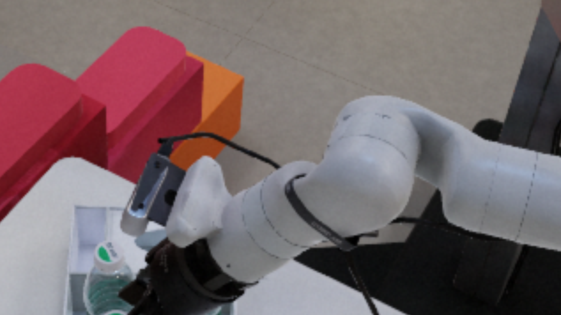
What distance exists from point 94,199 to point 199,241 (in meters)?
0.546

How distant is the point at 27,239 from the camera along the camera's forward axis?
1467 mm

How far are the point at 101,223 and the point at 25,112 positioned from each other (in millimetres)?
335

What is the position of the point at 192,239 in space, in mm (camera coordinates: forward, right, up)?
(976, -74, -69)

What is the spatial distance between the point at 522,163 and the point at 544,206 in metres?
0.035

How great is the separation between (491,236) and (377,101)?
0.461ft

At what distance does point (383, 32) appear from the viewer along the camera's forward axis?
2.608 m

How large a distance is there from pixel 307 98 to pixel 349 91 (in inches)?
3.69

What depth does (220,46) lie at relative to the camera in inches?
99.88

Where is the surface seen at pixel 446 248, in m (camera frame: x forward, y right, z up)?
(2.058, 0.285, -0.157)

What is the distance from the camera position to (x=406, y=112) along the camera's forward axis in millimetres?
916

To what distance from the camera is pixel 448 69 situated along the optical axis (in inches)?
100.08

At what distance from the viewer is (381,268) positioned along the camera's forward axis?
2.030 meters

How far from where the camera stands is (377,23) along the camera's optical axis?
8.617 ft

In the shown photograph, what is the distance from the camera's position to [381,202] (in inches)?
34.62

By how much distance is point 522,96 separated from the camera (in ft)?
5.450

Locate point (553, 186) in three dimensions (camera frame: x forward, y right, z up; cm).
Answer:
(87.1, 19.6, -2.1)
